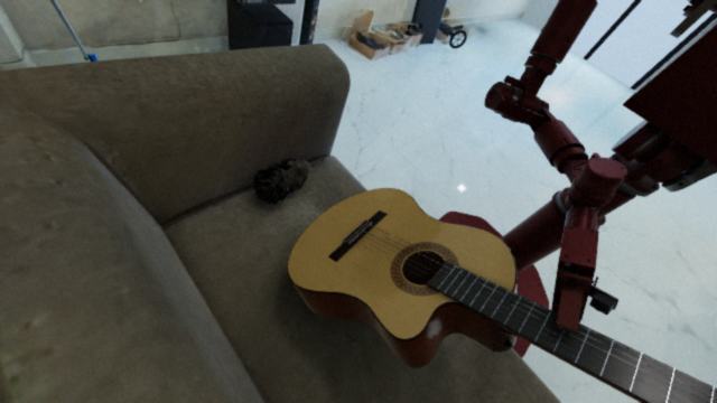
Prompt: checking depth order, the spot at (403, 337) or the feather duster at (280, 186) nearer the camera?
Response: spot at (403, 337)

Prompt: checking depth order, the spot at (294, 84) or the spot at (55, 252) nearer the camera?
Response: spot at (55, 252)

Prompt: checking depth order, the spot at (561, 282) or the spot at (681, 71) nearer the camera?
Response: spot at (561, 282)

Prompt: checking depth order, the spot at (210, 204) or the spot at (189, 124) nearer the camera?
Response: spot at (189, 124)

